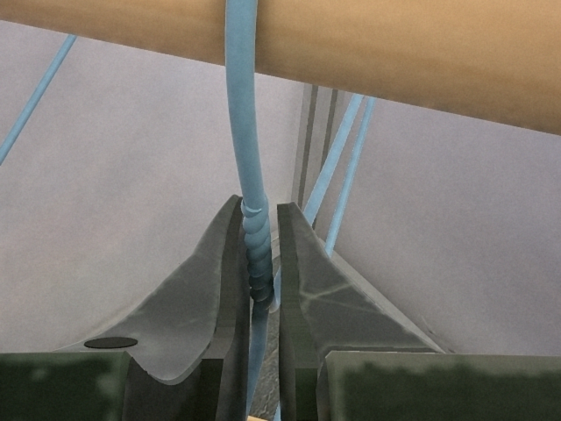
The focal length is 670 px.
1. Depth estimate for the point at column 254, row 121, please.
I'd say 3.6 in.
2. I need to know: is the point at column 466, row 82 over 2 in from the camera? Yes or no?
yes
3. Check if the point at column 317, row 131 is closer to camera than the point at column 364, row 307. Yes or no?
no
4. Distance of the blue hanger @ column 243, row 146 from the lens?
It's 3.8 in away.
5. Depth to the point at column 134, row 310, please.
It's about 3.5 in away.
